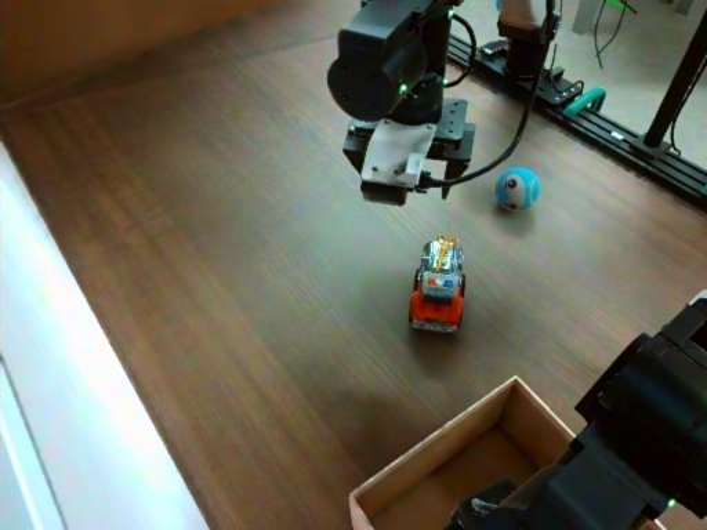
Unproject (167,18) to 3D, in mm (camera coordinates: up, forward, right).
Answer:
(486, 1050, -366)

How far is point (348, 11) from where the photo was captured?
3.694 ft

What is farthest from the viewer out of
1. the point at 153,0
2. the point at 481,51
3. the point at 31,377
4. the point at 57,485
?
the point at 153,0

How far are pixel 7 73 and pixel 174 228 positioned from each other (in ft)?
1.606

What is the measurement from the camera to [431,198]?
0.772 metres

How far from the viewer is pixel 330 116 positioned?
0.903 m

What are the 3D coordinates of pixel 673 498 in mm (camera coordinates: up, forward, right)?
(-119, 272, 163)

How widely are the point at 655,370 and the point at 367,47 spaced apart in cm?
27.1

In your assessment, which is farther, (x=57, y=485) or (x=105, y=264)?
(x=105, y=264)

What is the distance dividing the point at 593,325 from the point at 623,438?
0.358m

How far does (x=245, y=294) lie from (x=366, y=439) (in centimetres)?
24.3

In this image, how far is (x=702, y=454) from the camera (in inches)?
10.33

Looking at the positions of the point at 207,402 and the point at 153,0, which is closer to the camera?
the point at 207,402

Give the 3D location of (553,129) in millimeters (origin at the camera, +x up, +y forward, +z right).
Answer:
(219, 857, 321)

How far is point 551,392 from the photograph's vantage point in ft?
1.902

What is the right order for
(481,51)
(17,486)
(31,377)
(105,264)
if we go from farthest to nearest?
(481,51) → (105,264) → (31,377) → (17,486)

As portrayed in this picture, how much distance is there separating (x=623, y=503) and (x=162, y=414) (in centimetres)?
47.4

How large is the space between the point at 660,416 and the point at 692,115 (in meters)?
2.185

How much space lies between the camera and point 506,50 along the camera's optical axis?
925 mm

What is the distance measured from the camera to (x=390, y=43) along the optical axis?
1.236 ft

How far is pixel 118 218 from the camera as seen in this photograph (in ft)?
2.538

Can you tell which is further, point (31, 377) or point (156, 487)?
point (156, 487)

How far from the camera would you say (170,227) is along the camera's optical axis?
2.489ft
